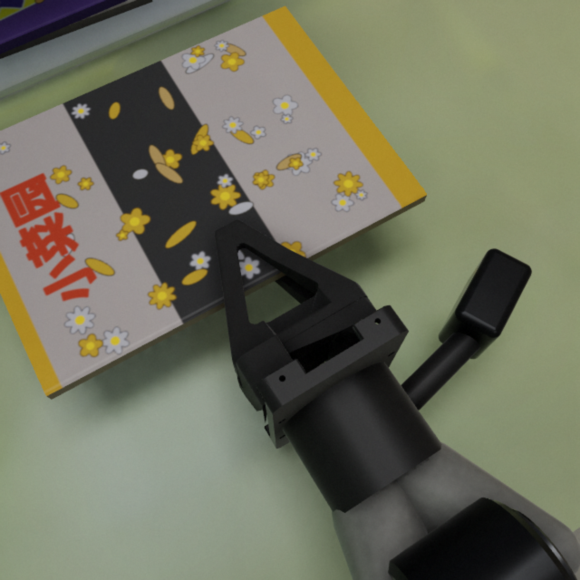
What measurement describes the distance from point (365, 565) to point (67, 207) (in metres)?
0.222

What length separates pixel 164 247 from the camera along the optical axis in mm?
322

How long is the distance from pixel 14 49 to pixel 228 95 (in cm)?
16.9

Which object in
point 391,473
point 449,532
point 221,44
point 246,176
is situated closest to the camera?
point 449,532

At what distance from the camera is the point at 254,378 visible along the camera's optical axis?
0.257m

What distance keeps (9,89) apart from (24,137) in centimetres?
9.8

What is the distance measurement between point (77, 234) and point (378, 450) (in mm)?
183

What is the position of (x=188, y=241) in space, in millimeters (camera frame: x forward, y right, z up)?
(323, -51, 24)

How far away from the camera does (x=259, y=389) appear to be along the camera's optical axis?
25.1cm

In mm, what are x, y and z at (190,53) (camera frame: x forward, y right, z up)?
(368, -57, 135)

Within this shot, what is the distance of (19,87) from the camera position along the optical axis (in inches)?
16.69

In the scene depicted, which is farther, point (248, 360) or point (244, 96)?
point (244, 96)

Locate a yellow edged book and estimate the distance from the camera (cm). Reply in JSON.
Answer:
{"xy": [92, 207], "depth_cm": 33.0}

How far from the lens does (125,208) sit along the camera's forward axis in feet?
1.083

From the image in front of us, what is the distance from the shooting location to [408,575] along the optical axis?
227 mm

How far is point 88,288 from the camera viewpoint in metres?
0.313

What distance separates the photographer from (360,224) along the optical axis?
0.327m

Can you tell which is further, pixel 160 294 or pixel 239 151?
pixel 239 151
